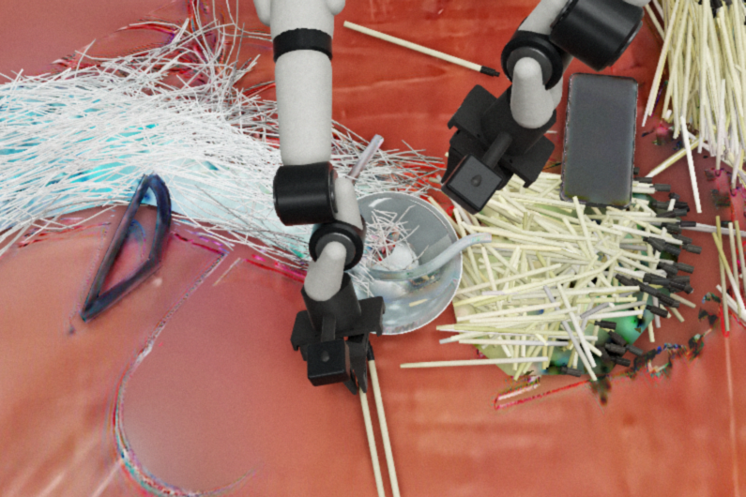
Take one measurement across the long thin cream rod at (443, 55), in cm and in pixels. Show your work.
Actual size ≈ 20.5 cm
Endpoints: (344, 23), (499, 74)
Size in pixels = sqrt((499 - 344)^2 + (74 - 23)^2) = 163 px
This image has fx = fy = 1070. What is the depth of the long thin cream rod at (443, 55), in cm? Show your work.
Depth = focal length * actual size / size in pixels = 1070 * 20.5 / 163 = 134.6 cm
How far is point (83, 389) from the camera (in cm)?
131.1
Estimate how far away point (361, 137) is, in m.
1.33
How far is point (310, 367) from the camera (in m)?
1.12
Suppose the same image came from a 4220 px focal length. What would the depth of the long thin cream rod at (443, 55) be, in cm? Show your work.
Depth = focal length * actual size / size in pixels = 4220 * 20.5 / 163 = 530.7 cm
